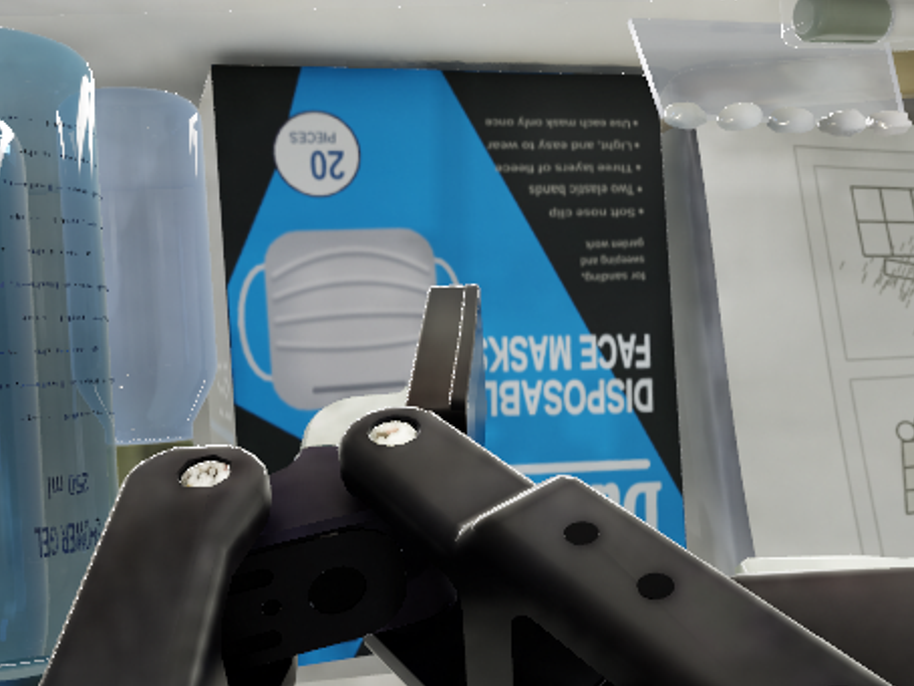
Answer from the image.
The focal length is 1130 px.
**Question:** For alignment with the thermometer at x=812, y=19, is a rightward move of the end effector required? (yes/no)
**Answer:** yes

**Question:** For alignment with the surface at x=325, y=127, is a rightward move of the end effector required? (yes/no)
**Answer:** no

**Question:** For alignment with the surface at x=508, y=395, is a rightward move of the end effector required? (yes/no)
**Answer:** no

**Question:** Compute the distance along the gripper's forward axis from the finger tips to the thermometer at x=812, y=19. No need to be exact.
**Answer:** 11 centimetres

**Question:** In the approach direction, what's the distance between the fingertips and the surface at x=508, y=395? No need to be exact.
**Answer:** 12 centimetres

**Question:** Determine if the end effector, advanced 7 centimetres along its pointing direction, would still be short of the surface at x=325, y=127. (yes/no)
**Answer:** yes

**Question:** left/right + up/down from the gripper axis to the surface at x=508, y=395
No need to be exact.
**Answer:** 4 centimetres to the left / 9 centimetres down

